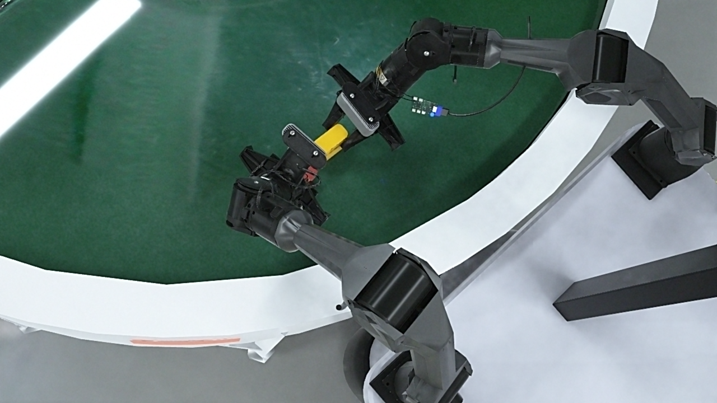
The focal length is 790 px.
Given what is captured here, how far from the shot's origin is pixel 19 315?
113.4 centimetres

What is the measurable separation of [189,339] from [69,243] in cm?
23.5

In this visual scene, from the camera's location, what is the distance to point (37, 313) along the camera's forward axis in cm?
113.9

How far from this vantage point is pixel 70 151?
124.4cm

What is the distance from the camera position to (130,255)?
4.004ft

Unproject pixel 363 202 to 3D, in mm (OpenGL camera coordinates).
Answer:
(8, -2, -1306)

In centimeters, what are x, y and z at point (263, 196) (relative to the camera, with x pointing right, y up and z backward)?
(-12.2, 0.6, -101.6)

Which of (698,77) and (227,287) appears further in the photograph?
(698,77)

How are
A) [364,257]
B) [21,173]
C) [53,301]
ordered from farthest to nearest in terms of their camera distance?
[21,173] → [53,301] → [364,257]

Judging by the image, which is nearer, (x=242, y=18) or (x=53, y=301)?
(x=53, y=301)

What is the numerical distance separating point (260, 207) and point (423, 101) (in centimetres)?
33.2

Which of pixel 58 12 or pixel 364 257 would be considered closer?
pixel 364 257

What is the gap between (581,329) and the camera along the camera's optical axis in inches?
52.90

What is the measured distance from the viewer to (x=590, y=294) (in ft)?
3.997

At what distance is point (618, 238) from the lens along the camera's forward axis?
54.92 inches

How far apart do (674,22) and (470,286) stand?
1.573 meters

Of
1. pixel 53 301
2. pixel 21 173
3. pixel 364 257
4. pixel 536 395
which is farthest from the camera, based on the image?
pixel 536 395

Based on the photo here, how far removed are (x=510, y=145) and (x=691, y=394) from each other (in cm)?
52.9

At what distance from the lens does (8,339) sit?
75.50 inches

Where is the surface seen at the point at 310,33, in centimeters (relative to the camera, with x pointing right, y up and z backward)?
(-8.4, 29.1, -136.4)

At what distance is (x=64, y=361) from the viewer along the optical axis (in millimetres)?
1927

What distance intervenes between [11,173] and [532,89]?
0.883m

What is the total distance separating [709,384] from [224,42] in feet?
3.346
